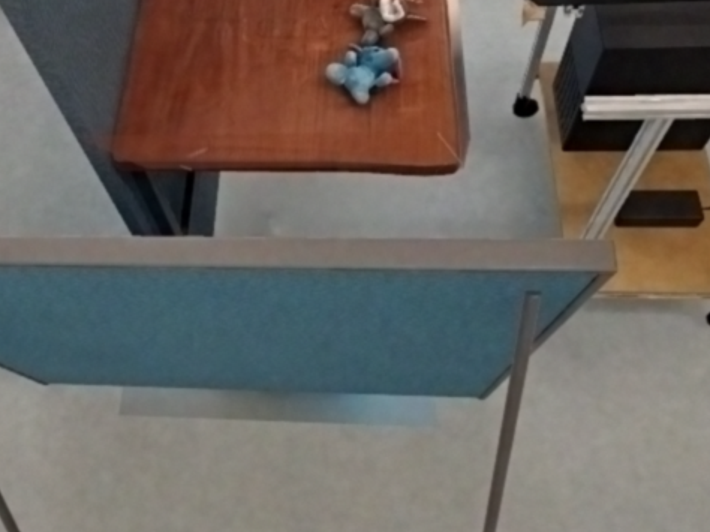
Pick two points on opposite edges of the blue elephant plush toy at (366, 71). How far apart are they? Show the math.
Real size ~ 6.2 cm
Opposite edges: (349, 91), (385, 49)
Apparent size = sqrt((385 - 349)**2 + (91 - 49)**2) = 55 px
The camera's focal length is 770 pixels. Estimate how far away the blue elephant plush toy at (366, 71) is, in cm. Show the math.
Distance = focal length * real size / apparent size = 770 * 6.2 / 55 = 86.8 cm
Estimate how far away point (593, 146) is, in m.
1.428
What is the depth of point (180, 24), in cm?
99.1
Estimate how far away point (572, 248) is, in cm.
69.2
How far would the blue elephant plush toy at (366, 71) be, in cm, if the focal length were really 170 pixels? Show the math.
Distance = focal length * real size / apparent size = 170 * 6.2 / 55 = 19.2 cm
